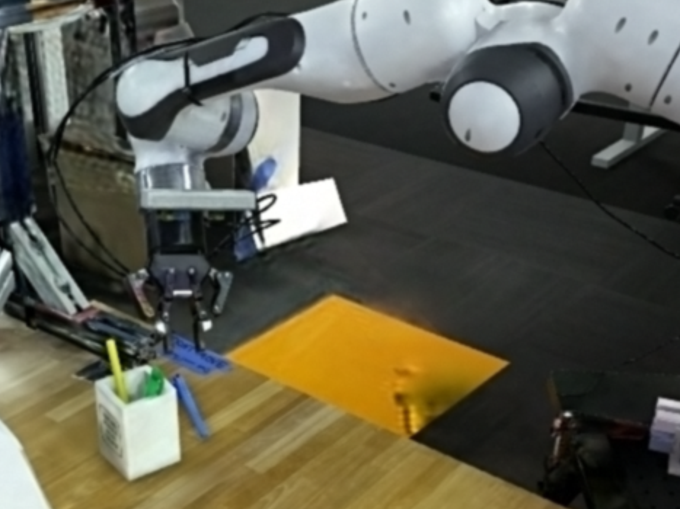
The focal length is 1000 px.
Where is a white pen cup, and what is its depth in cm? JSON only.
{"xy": [153, 426], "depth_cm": 109.6}
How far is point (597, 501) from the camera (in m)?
1.07
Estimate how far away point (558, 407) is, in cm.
123.5
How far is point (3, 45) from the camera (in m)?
1.25
